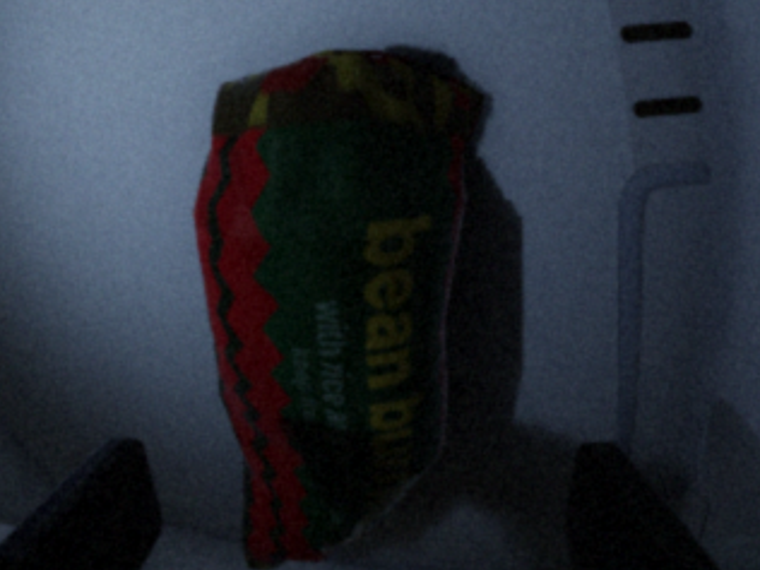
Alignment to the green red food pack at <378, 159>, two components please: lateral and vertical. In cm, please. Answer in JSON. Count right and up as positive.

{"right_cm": 0.3, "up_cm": 5.5}

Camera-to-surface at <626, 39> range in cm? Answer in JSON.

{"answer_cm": 7.5}

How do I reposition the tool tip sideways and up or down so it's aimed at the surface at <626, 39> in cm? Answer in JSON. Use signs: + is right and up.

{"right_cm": 5.4, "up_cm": 8.4}

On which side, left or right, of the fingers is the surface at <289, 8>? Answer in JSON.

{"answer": "left"}

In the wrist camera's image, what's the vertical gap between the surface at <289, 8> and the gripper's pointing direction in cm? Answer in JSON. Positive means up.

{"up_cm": 9.4}

